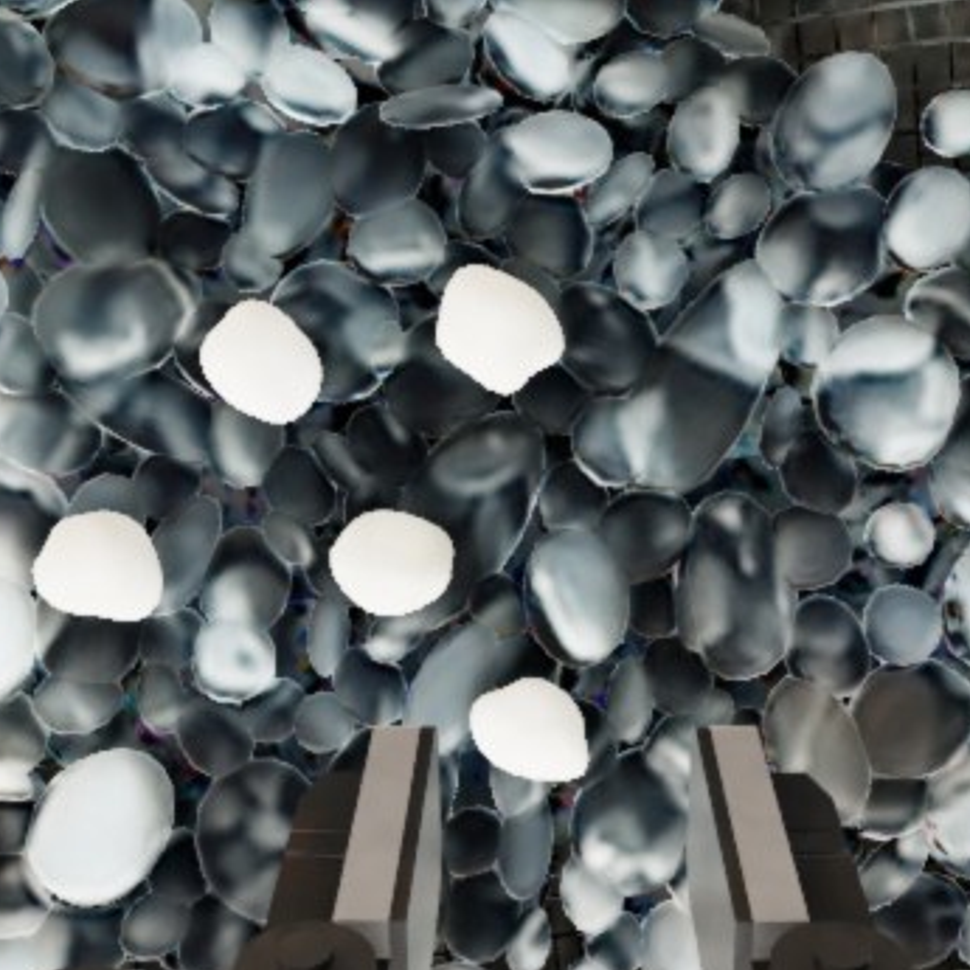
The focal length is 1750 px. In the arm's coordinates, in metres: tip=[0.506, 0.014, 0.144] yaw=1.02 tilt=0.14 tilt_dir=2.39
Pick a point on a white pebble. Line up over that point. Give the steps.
White pebble: pixel (392, 572)
Going straight down, the gripper lands at: (530, 459)
Gap right in the image ~ -0.027 m
Gap up in the image ~ -0.017 m
Image right, in the arm's axes = (cos(yaw), sin(yaw)) = (cos(1.02), sin(1.02)) = (0.523, 0.852)
Image up, in the arm's axes = (-sin(yaw), cos(yaw)) = (-0.852, 0.523)
Move = gap right * image right + gap up * image up = -0.027 * (0.523, 0.852) + (-0.017) * (-0.852, 0.523) = (0.000, -0.032) m
Goal = tip + move = (0.506, 0.014) + (0.000, -0.032) = (0.506, -0.018) m
Length of the move = sqrt(0.000**2 + (-0.032)**2) = 0.032 m
Lined up before moving (within 0.02 m)? 0.032 >= 0.02, so no
